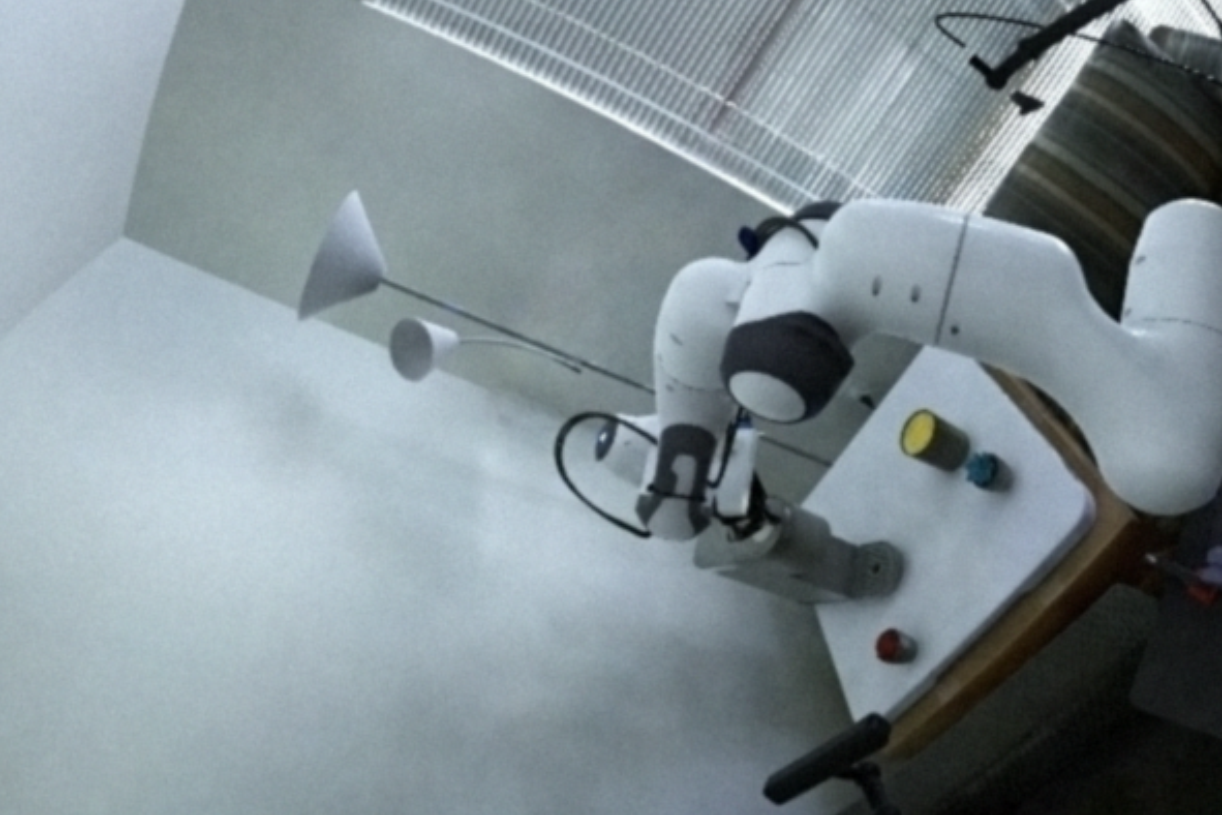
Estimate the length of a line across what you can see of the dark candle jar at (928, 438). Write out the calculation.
Real size ≈ 13.0 cm
Opposite edges: (903, 425), (966, 457)
Size in the image = √((966 − 903)² + (457 − 425)²) = 71 px
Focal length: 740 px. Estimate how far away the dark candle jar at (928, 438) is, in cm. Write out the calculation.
Depth = focal length × real size / size in the image = 740 × 13.0 / 71 = 135.5 cm
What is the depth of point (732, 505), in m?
1.04
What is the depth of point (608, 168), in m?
1.60
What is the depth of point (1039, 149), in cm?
127.2
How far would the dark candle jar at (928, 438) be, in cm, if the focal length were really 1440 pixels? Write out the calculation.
Depth = focal length × real size / size in the image = 1440 × 13.0 / 71 = 263.7 cm
